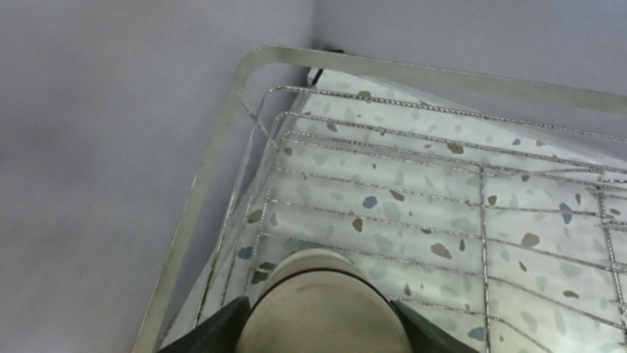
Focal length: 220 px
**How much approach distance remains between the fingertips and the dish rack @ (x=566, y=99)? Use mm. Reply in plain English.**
Looking down the gripper's axis, the fingertips are behind the dish rack @ (x=566, y=99) by 79 millimetres.

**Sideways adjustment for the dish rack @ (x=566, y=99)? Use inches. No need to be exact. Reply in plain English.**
In the left-right direction, the dish rack @ (x=566, y=99) is displaced from the claw by 6 inches to the right.

